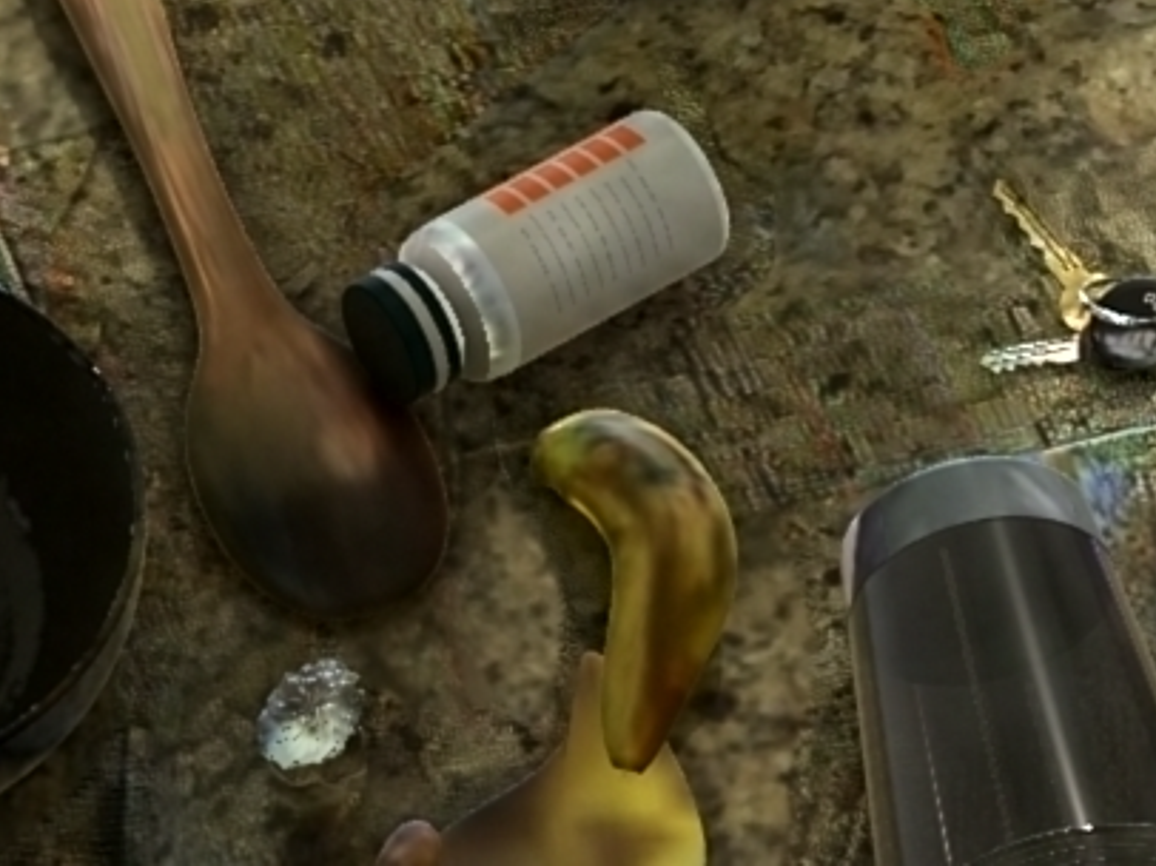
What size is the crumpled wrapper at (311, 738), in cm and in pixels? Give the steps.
Actual size ~ 3.3 cm
Endpoints: (308, 663), (313, 783)
Size in pixels = sqrt((313 - 308)**2 + (783 - 663)**2) = 120 px
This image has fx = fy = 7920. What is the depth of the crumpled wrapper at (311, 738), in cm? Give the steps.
Depth = focal length * actual size / size in pixels = 7920 * 3.3 / 120 = 217.8 cm
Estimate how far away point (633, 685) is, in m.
2.218
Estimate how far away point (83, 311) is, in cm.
231.3
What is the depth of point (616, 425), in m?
2.263
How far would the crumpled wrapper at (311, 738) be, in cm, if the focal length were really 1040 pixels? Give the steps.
Depth = focal length * actual size / size in pixels = 1040 * 3.3 / 120 = 28.6 cm
